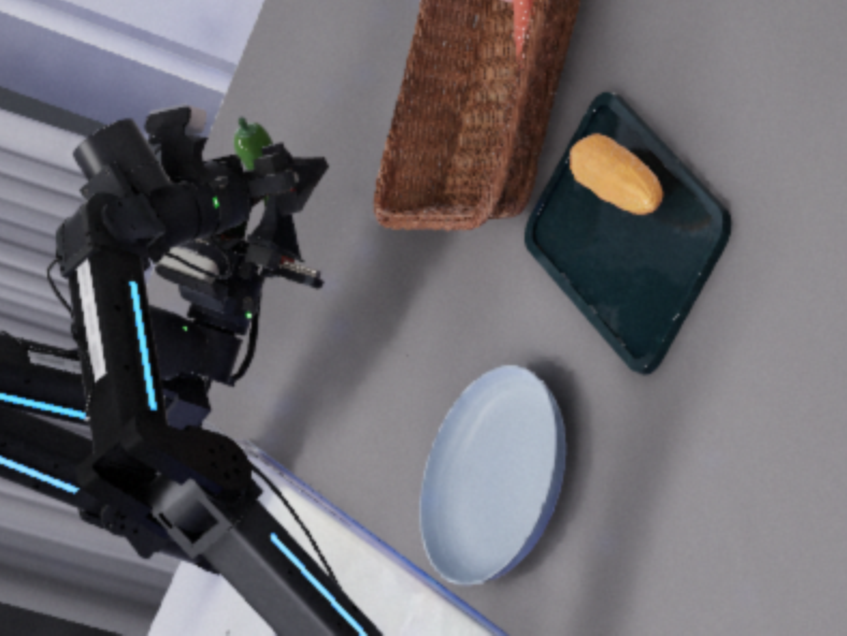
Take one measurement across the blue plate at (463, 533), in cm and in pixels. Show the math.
Actual size ≈ 19.7 cm
Opposite edges: (457, 584), (528, 370)
Apparent size = sqrt((528 - 457)^2 + (584 - 370)^2) = 225 px
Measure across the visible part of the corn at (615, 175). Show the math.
Actual size ≈ 4.7 cm
Opposite edges: (600, 197), (631, 154)
Apparent size = sqrt((631 - 600)^2 + (197 - 154)^2) = 53 px
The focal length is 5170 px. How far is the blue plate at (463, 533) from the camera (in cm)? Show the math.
Distance from the camera = focal length * actual size / apparent size = 5170 * 19.7 / 225 = 452.7 cm
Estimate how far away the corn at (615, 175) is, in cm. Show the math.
Distance from the camera = focal length * actual size / apparent size = 5170 * 4.7 / 53 = 458.5 cm
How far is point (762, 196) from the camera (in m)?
4.343
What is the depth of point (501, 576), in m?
4.497
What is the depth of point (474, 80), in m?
4.730
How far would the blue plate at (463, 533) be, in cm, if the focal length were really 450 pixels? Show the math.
Distance from the camera = focal length * actual size / apparent size = 450 * 19.7 / 225 = 39.4 cm
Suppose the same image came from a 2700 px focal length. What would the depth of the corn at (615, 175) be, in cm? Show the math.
Distance from the camera = focal length * actual size / apparent size = 2700 * 4.7 / 53 = 239.4 cm
